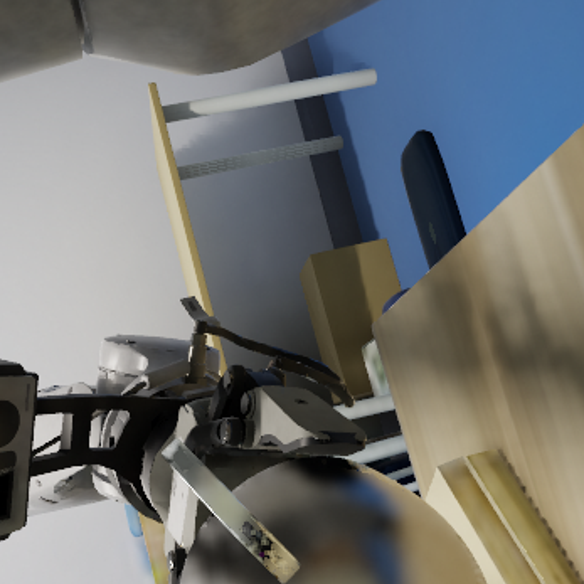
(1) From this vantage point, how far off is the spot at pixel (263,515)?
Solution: approx. 15.3 cm
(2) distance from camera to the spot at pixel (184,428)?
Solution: approx. 25.9 cm
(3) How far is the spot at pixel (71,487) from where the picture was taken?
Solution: approx. 39.9 cm
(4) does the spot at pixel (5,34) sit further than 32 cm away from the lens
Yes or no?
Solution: no
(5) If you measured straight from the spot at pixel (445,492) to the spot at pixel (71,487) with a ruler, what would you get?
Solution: approx. 24.0 cm
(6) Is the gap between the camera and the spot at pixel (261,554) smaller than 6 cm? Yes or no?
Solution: no
